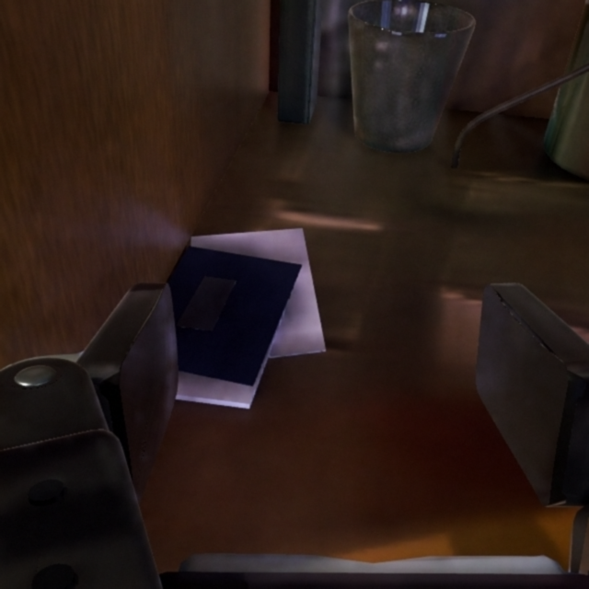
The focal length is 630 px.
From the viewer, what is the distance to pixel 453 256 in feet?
1.00

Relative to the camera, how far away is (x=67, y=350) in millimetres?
193

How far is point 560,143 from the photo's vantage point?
378 millimetres

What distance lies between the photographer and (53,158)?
169 mm

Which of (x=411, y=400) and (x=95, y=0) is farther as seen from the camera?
(x=411, y=400)

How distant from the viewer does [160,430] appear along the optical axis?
10.2 cm

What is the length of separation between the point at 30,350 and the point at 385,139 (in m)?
0.27

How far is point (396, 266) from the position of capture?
29.6 centimetres

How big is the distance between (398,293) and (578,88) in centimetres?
18.0

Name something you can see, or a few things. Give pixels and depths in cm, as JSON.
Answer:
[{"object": "cards", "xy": [225, 334], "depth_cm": 24.8}, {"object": "drinking glass", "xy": [398, 52], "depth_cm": 34.4}]

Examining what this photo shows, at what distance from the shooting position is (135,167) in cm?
22.8

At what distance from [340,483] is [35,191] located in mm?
125

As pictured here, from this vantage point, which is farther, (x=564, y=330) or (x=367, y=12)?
(x=367, y=12)

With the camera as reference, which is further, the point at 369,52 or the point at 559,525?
the point at 369,52

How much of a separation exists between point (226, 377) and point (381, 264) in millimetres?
104

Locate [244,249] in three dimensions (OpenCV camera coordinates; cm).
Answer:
(-2.4, -2.1, 30.0)

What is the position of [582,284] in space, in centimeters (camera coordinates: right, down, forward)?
(13.3, -0.4, 29.1)

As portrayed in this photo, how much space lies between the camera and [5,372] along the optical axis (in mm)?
72
